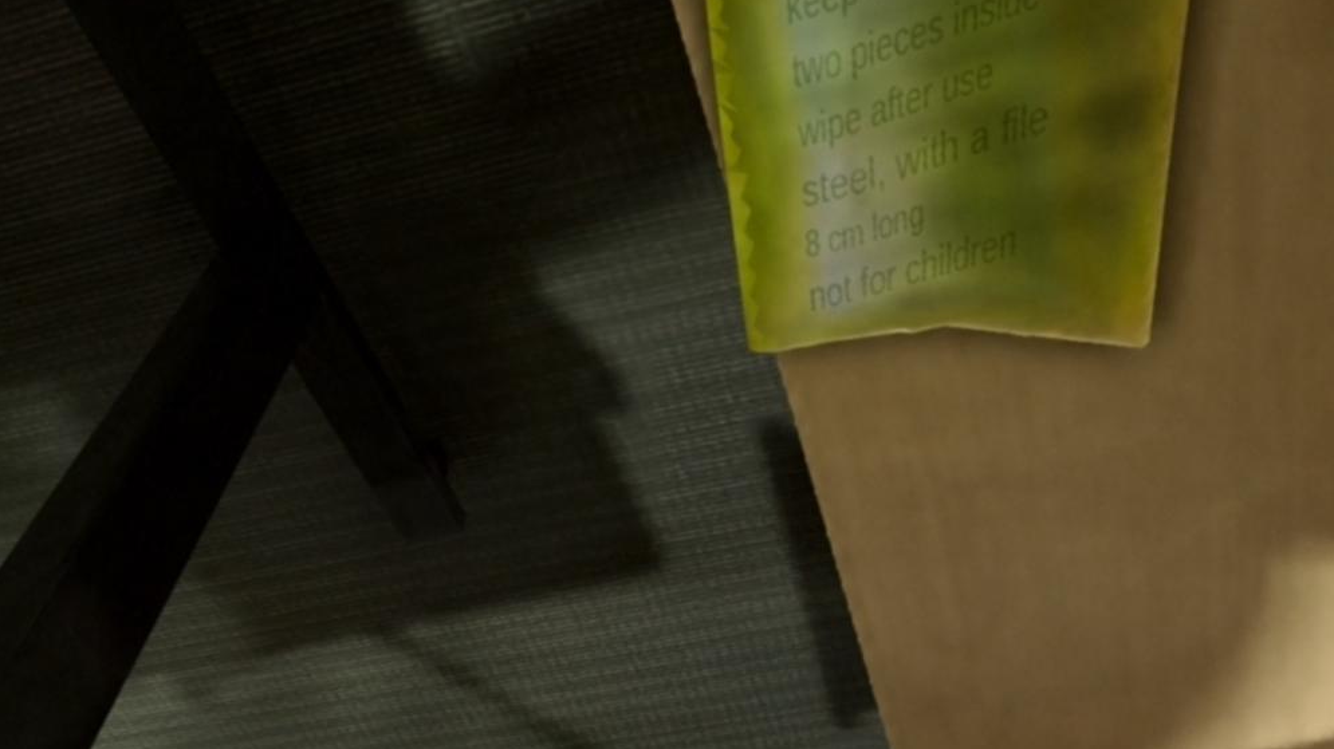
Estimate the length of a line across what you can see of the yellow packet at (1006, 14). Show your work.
Physical size ~ 5.9 cm
Edges: (708, 18), (1186, 13)
Size in pixels = sqrt((1186 - 708)**2 + (18 - 13)**2) = 478 px
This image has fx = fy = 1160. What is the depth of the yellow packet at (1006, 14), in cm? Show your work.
Depth = focal length * physical size / size in pixels = 1160 * 5.9 / 478 = 14.3 cm
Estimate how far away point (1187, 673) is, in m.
0.225
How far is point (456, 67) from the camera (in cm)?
96.9
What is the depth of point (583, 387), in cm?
116.1
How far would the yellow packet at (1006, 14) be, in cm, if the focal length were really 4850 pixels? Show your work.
Depth = focal length * physical size / size in pixels = 4850 * 5.9 / 478 = 59.9 cm
